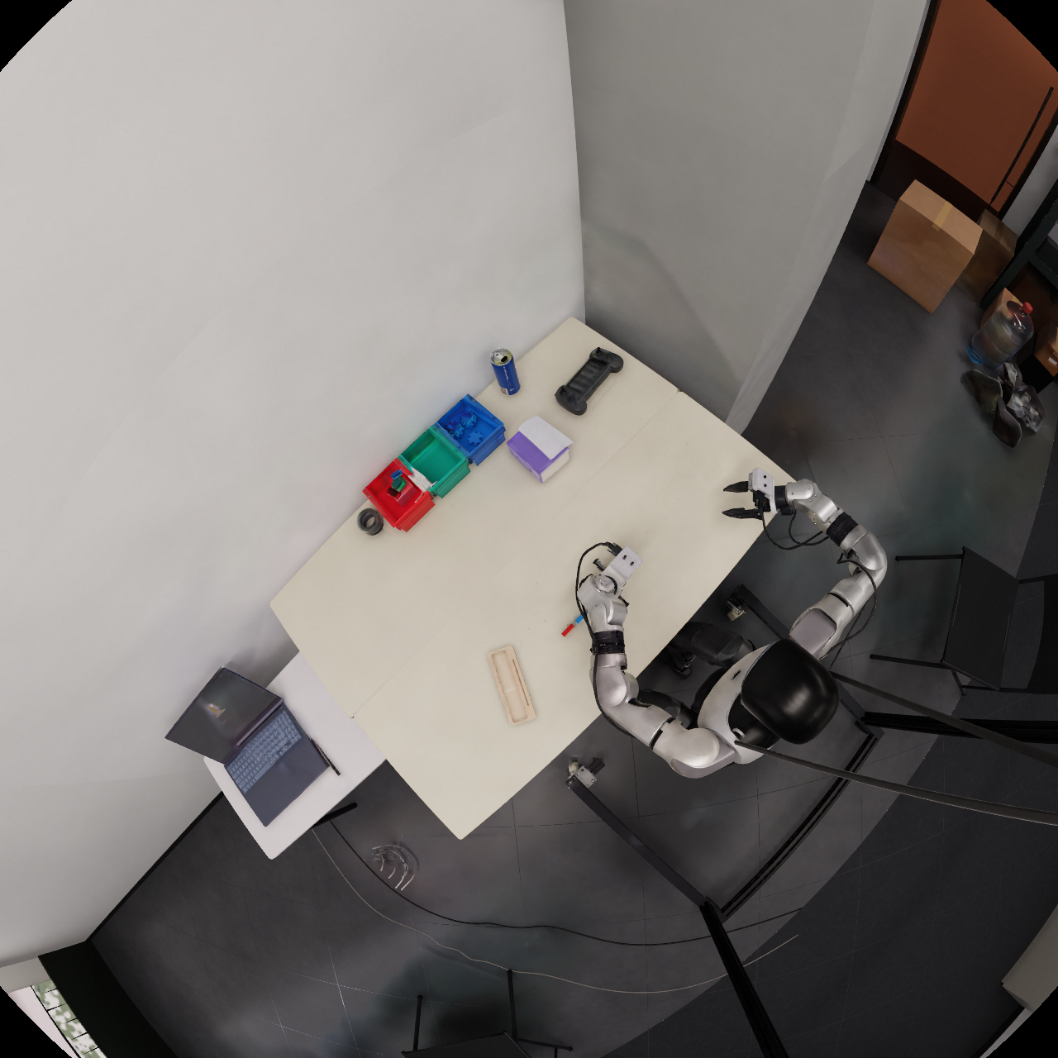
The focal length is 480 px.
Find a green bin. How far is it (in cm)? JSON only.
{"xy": [432, 464], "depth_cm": 124.1}
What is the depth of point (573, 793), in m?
1.640
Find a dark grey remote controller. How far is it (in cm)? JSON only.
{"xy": [592, 368], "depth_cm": 122.9}
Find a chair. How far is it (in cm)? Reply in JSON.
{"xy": [973, 622], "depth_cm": 125.4}
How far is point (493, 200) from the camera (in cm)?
82.2
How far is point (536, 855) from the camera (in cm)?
158.1
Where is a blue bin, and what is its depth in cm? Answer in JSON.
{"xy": [486, 421], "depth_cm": 123.4}
